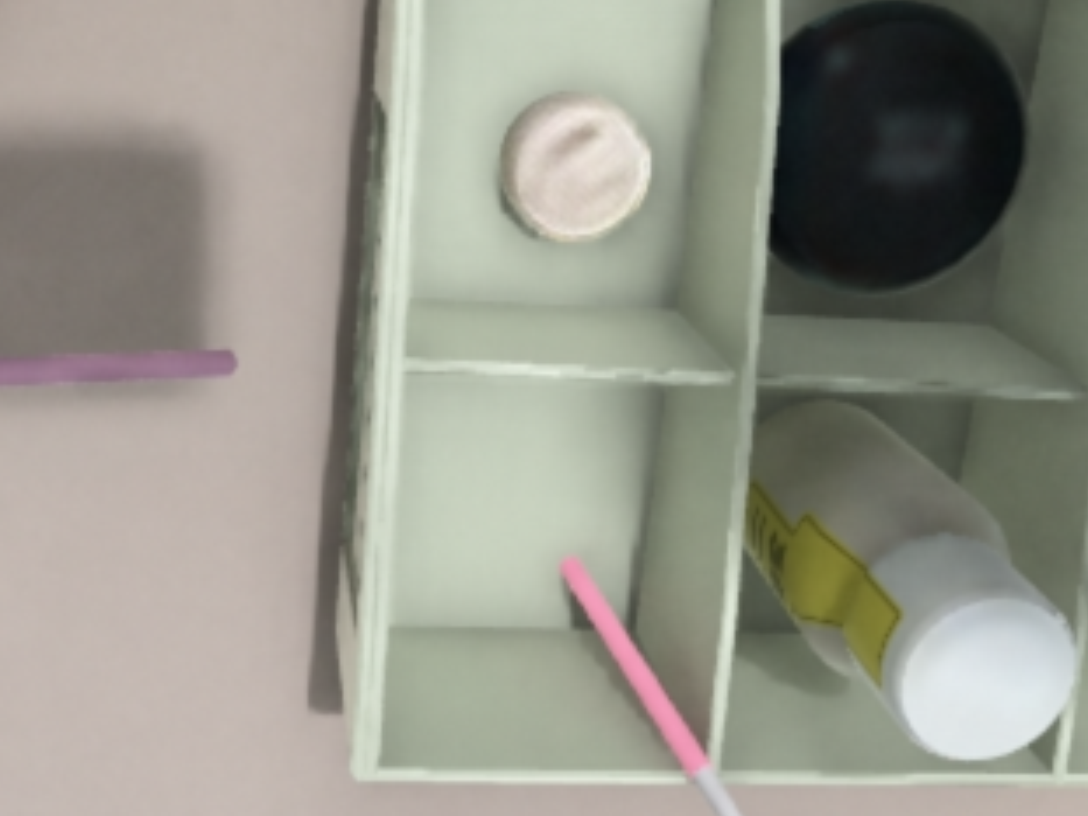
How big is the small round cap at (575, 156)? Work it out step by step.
Real span ≈ 3.2 cm
Edges: (575, 91), (575, 241)
Span in pixels = 241 - 91 = 150 px
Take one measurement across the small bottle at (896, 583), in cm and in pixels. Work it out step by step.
Real span ≈ 4.5 cm
Edges: (822, 658), (979, 501)
Span in pixels = √((979 - 822)² + (658 - 501)²) = 222 px
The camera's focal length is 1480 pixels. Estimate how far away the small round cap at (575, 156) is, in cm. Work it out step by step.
Distance = focal length · real span / span in pixels = 1480 · 3.2 / 150 = 31.6 cm
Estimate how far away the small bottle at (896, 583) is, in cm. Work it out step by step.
Distance = focal length · real span / span in pixels = 1480 · 4.5 / 222 = 30.0 cm
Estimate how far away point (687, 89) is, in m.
0.326
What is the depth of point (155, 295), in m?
0.330
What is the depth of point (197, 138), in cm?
32.1
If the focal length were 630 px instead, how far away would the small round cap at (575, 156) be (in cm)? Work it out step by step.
Distance = focal length · real span / span in pixels = 630 · 3.2 / 150 = 13.4 cm
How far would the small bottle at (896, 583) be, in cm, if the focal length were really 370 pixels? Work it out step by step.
Distance = focal length · real span / span in pixels = 370 · 4.5 / 222 = 7.5 cm
